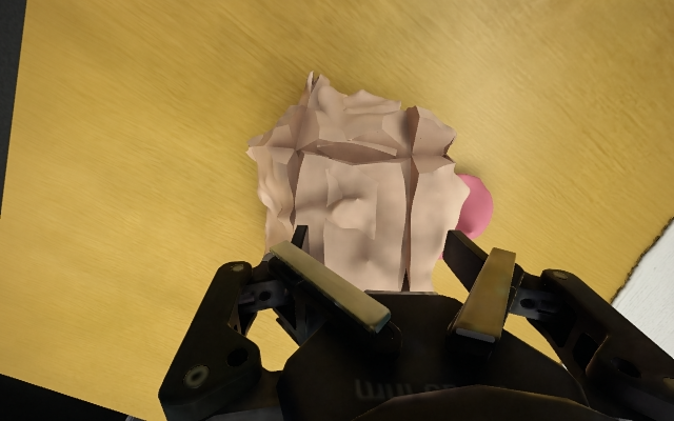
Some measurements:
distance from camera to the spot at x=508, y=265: 10.1cm.
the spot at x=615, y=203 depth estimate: 28.3cm.
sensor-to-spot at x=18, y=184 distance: 27.5cm.
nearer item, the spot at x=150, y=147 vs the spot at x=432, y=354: The spot at x=432, y=354.
